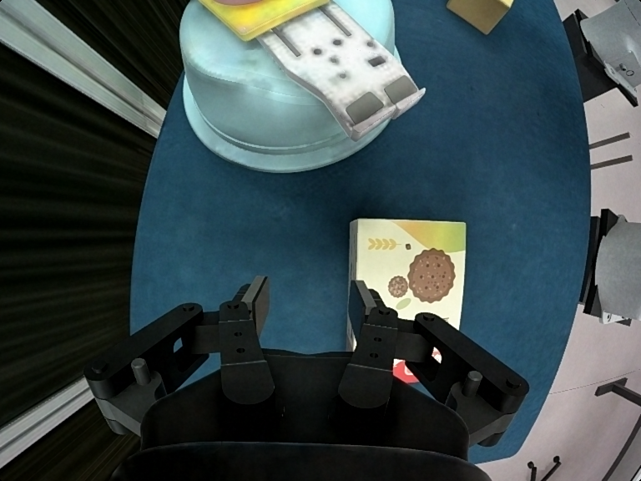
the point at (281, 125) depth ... 8.1 inches
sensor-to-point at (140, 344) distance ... 2.9 inches
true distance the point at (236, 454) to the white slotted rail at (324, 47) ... 7.7 inches
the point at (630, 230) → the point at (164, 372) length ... 21.8 inches
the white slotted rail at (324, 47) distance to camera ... 5.8 inches
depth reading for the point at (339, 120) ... 6.2 inches
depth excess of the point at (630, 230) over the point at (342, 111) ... 3.0 inches
